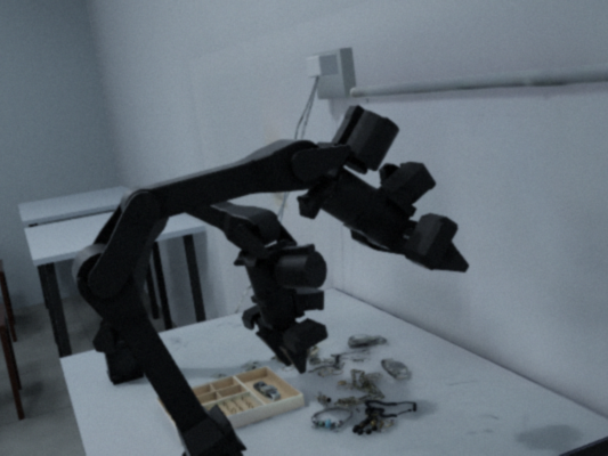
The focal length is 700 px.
Determine whether the black beaded bracelet located at 359,428 is positioned at a distance of less than 57 cm from the camera. (yes/no)
No
Is it the case that the silver charm bangle located at 314,421 is closer to the camera than point 338,356? (yes/no)
Yes
Which sits in front relative to the camera, point 359,141 or point 369,418? Tell me briefly.
Point 359,141, it seems.
Tell me how far into the scene point 265,402 sits, measured from the camera. Tell me briefly.
Close to 120.5 cm.
Estimate depth: point 270,319. Tell me briefly.
Looks like 112.2 cm.
Straight-line distance, point 265,402 to point 369,418? Tell me briefly.
About 20.2 cm apart.
